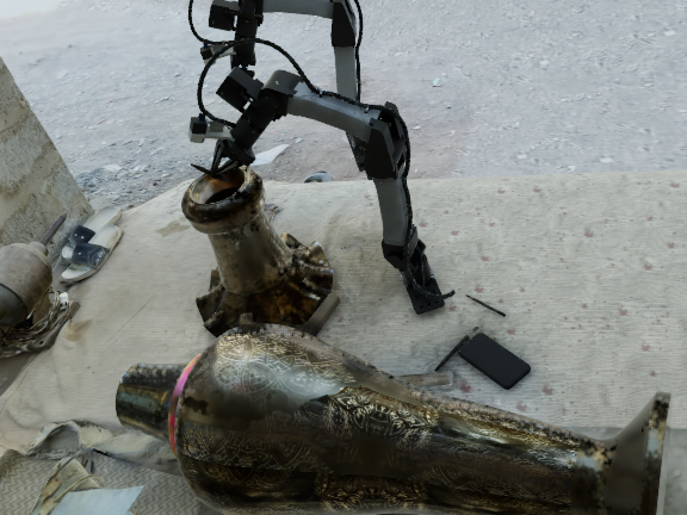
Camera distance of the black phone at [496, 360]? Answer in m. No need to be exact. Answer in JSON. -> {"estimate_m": 1.7}
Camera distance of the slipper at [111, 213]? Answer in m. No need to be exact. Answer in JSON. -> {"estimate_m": 2.5}
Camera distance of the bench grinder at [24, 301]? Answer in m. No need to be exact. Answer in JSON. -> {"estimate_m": 2.0}
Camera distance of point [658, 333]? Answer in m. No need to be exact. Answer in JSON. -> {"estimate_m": 1.6}
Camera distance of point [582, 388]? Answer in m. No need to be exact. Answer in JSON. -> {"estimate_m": 1.6}
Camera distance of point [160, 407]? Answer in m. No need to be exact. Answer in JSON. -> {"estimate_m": 1.5}
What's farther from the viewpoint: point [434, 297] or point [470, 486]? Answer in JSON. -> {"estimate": "point [434, 297]"}
